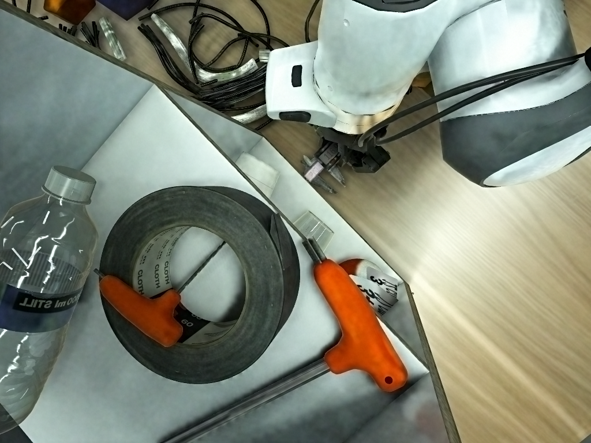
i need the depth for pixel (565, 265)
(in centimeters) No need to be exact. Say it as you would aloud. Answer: fifty-five centimetres
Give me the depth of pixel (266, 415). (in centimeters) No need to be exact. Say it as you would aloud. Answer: thirty-one centimetres
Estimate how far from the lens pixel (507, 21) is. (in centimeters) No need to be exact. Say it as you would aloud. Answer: twenty-seven centimetres
